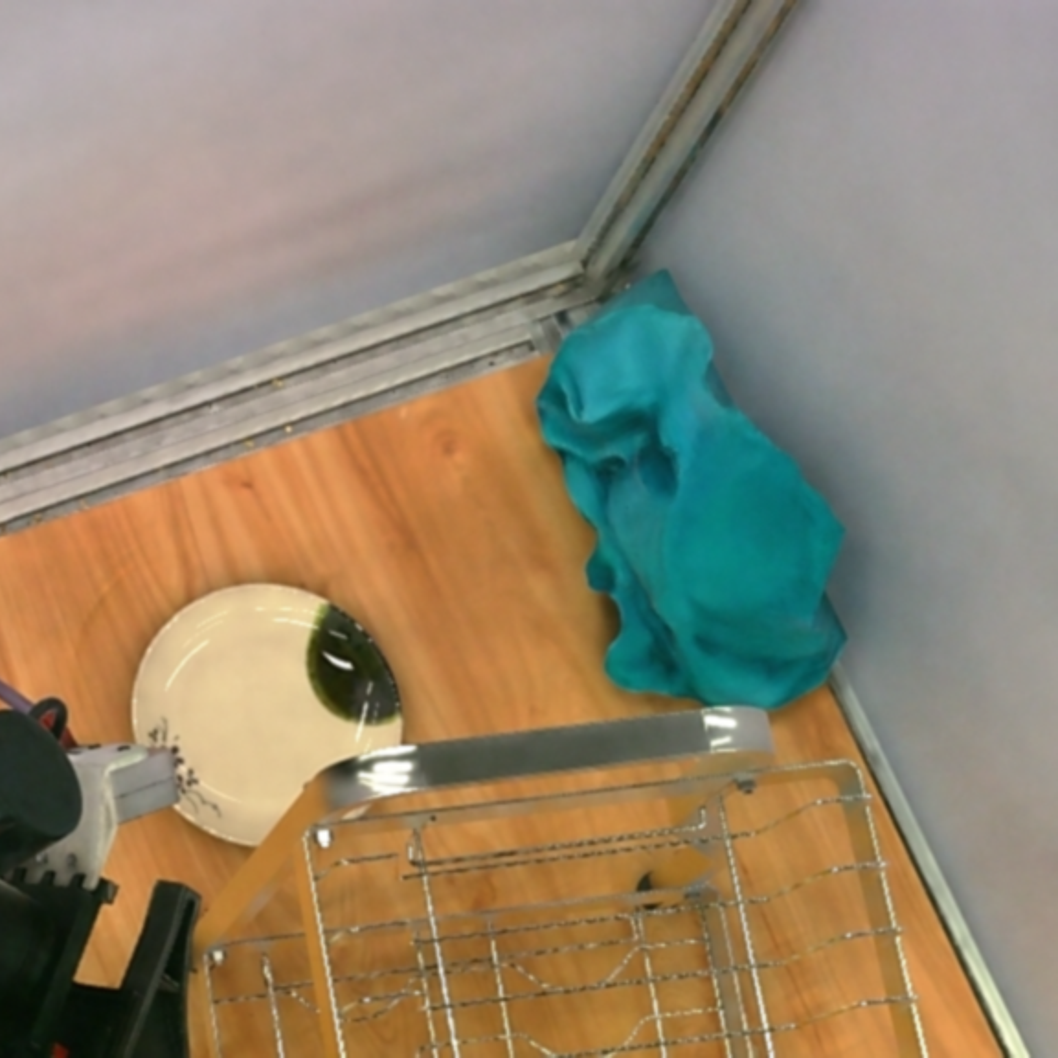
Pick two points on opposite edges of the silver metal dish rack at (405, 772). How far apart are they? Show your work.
Real size ~ 31.0 cm
Edges: (230, 881), (887, 881)
Size in the image = 887 - 230 = 657 px
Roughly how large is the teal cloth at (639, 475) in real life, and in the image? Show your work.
Real size ~ 23.5 cm
Edges: (555, 354), (793, 699)
Size in the image = sqrt((793 - 555)**2 + (699 - 354)**2) = 419 px
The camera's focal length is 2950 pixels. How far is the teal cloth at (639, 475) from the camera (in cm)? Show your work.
Distance = focal length * real size / size in the image = 2950 * 23.5 / 419 = 165.5 cm
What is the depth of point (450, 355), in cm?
175.2
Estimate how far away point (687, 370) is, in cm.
166.3
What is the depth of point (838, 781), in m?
1.310
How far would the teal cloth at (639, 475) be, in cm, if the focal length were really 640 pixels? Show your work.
Distance = focal length * real size / size in the image = 640 * 23.5 / 419 = 35.9 cm
